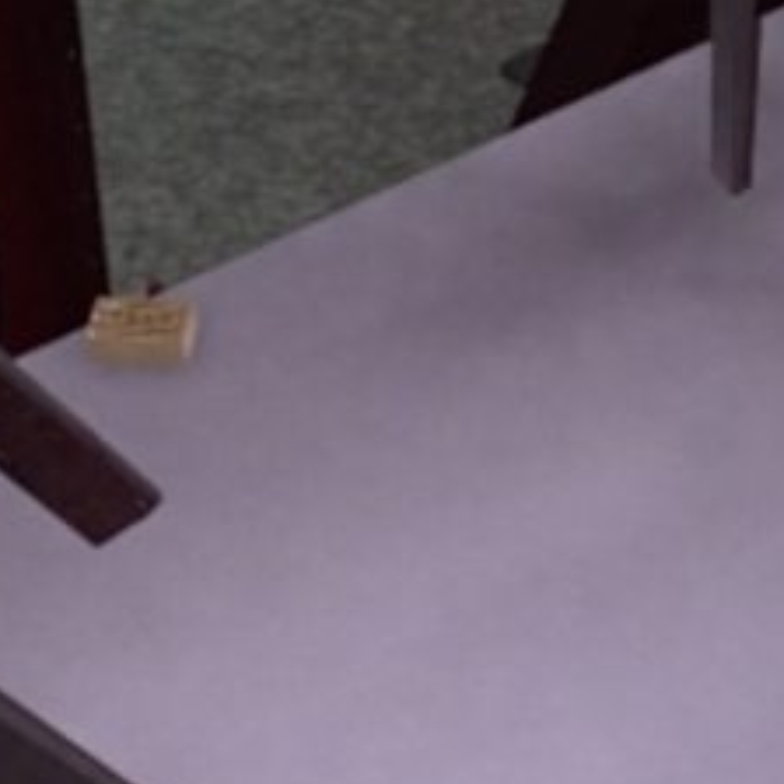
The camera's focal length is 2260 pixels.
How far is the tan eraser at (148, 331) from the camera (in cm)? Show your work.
Real size ≈ 3.6 cm
Endpoints: (88, 328), (195, 334)
Apparent size = √((195 − 88)² + (334 − 328)²) = 107 px
Depth = focal length × real size ÷ apparent size = 2260 × 3.6 ÷ 107 = 76.0 cm
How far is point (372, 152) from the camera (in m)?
2.03
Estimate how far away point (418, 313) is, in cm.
76.2
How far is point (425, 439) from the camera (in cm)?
71.6
